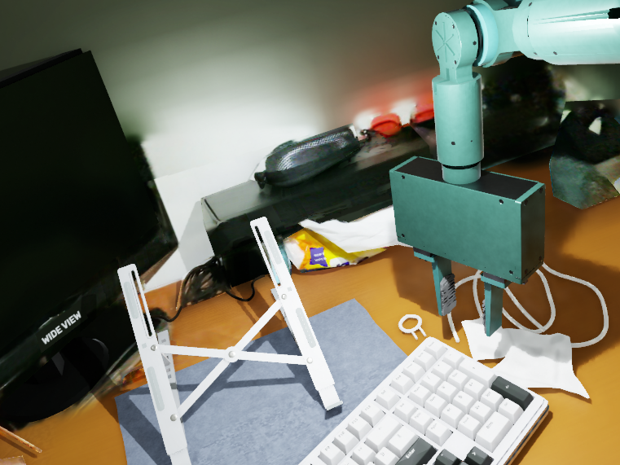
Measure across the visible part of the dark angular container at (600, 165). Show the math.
Real size ~ 14.7 cm
Edges: (609, 99), (613, 196)
Size in pixels = sqrt((613 - 609)**2 + (196 - 99)**2) = 97 px
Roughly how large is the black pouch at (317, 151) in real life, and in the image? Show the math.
Real size ~ 16.1 cm
Edges: (262, 182), (355, 131)
Size in pixels = sqrt((355 - 262)**2 + (182 - 131)**2) = 106 px
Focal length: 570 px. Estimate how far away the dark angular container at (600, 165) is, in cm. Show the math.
Distance from the camera = focal length * real size / size in pixels = 570 * 14.7 / 97 = 86.4 cm
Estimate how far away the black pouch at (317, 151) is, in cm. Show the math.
Distance from the camera = focal length * real size / size in pixels = 570 * 16.1 / 106 = 86.6 cm
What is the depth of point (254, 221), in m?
0.726
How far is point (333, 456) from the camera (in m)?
0.537
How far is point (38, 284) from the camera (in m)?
0.709
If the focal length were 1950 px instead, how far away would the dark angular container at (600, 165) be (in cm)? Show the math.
Distance from the camera = focal length * real size / size in pixels = 1950 * 14.7 / 97 = 295.5 cm
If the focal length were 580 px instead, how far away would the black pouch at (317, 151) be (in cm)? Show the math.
Distance from the camera = focal length * real size / size in pixels = 580 * 16.1 / 106 = 88.1 cm
